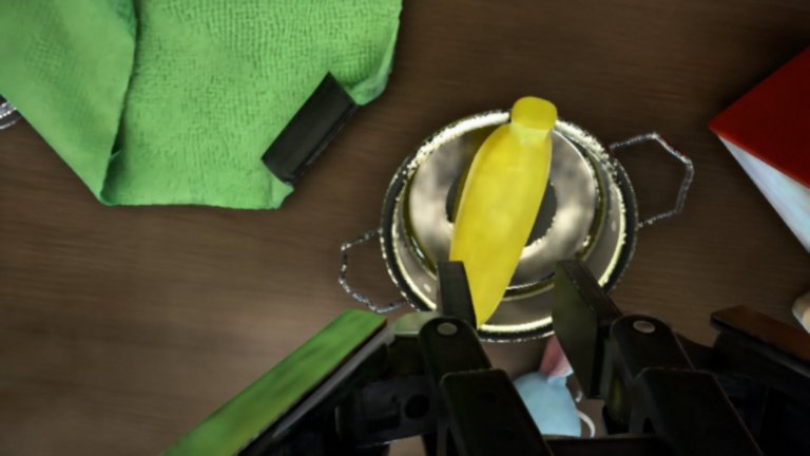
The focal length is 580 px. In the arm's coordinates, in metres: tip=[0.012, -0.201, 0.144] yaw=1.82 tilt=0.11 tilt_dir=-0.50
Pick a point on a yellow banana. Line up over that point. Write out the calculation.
Yellow banana: at (524, 154)
Where the gripper would land: (492, 209)
Gap right in the picture ≈ 0.009 m
Gap up in the picture ≈ 0.024 m
Picture right, in the arm's axes = (cos(yaw), sin(yaw)) = (cos(1.82), sin(1.82)) = (-0.247, 0.969)
Picture up, in the arm's axes = (-sin(yaw), cos(yaw)) = (-0.969, -0.247)
Move = gap right × picture right + gap up × picture up = 0.009 × (-0.247, 0.969) + 0.024 × (-0.969, -0.247) = (-0.025, 0.003) m
Goal = tip + move = (0.012, -0.201) + (-0.025, 0.003) = (-0.013, -0.198) m
Distance to move = √((-0.025)² + 0.003²) = 0.025 m
Already lined up (within 0.02 m)? 0.025 ≥ 0.02, so no
